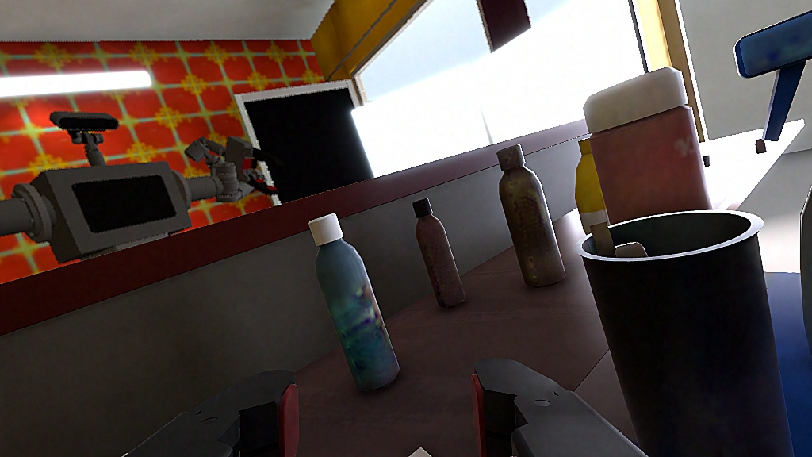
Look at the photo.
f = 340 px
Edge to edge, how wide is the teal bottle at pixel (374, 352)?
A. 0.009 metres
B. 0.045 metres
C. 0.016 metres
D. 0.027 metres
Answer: B. 0.045 metres
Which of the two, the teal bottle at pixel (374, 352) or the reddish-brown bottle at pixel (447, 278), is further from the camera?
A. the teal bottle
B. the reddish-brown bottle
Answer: B. the reddish-brown bottle
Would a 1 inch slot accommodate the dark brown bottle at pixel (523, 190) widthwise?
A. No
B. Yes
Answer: A. No
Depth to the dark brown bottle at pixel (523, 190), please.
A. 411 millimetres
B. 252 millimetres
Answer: A. 411 millimetres
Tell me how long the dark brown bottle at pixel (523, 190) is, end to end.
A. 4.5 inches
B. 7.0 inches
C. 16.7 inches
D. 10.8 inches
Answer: B. 7.0 inches
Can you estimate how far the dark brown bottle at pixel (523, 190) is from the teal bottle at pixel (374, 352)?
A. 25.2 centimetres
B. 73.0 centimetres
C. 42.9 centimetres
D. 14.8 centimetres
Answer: A. 25.2 centimetres
